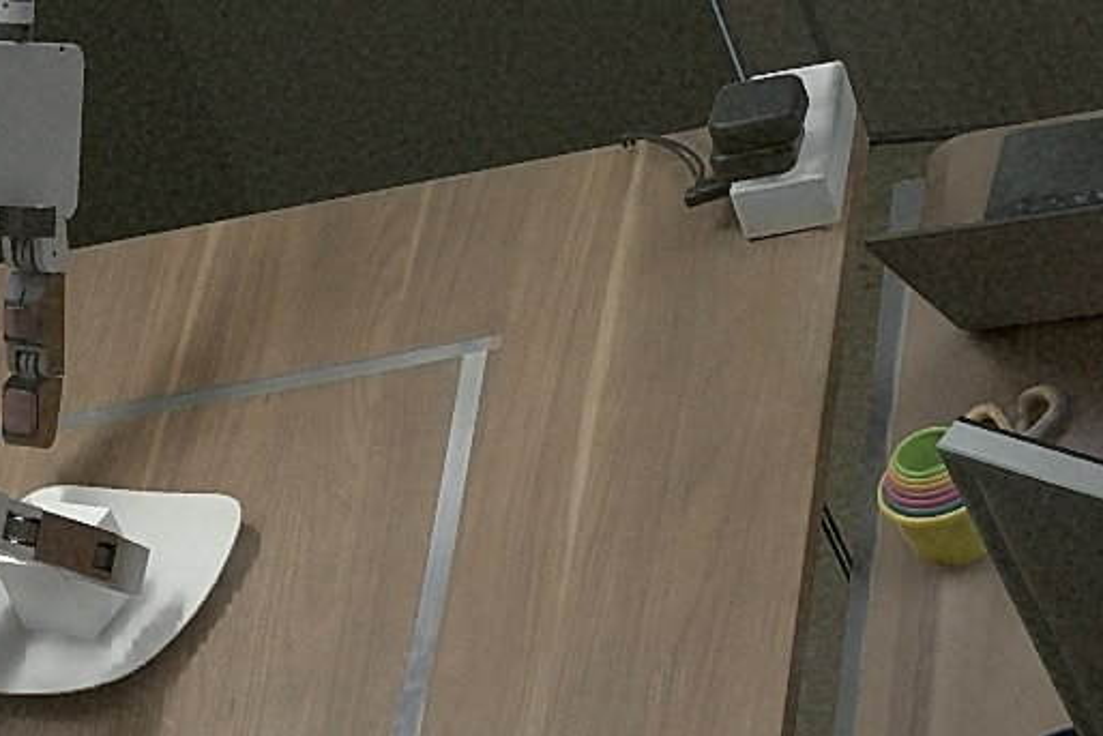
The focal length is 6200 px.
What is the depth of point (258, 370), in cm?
455.0
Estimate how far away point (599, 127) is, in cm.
602.9
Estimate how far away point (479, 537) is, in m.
4.30
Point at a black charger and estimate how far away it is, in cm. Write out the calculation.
Location: (765, 125)
Edges: (708, 124), (808, 105)
Size in the image = √((808 − 708)² + (124 − 105)²) = 102 px
Real size ≈ 7.3 cm
Depth = focal length × real size ÷ size in the image = 6200 × 7.3 ÷ 102 = 443.7 cm
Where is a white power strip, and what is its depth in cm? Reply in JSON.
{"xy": [829, 140], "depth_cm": 443.4}
